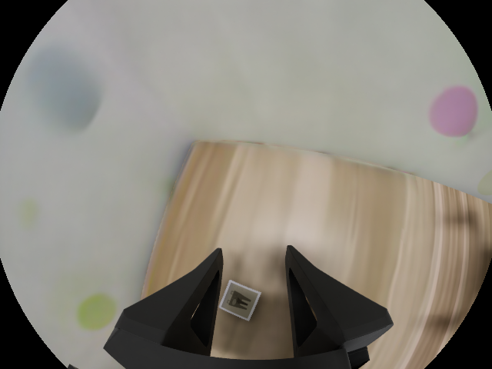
sideways and up-down end effector shift to the spot at <241, 208> (cm) = left 1.2, up 0.2
sideways and up-down end effector shift to the spot at <270, 152> (cm) = right 1.6, up 4.7
the spot at <213, 240> lateral position vs fingertips (cm) = left 3.7
the spot at <213, 240> forward offset from the gripper tips along the gripper's axis (cm) = 3.9
approach-axis distance from the jaw tips to the spot at <241, 208> (cm) = 5.6
